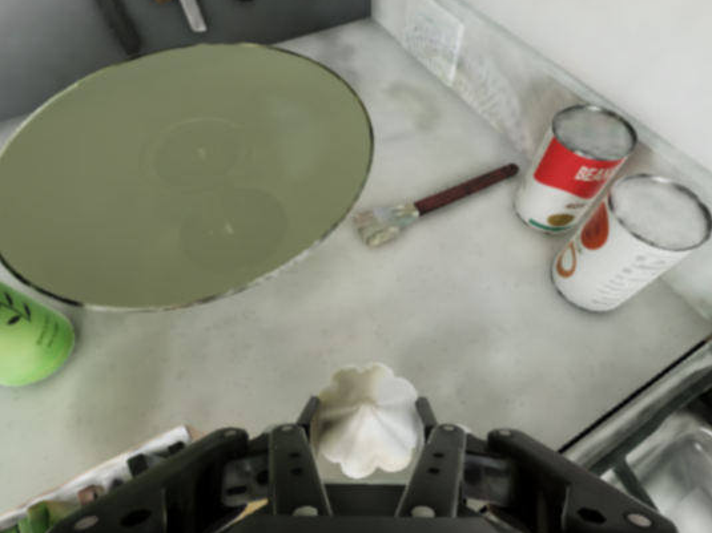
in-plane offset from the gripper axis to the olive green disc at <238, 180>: left by 106 millimeters, up by 143 millimeters
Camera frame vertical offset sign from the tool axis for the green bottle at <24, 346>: up
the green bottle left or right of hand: left
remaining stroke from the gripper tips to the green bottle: 109 millimeters
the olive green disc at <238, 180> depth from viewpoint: 302 millimeters
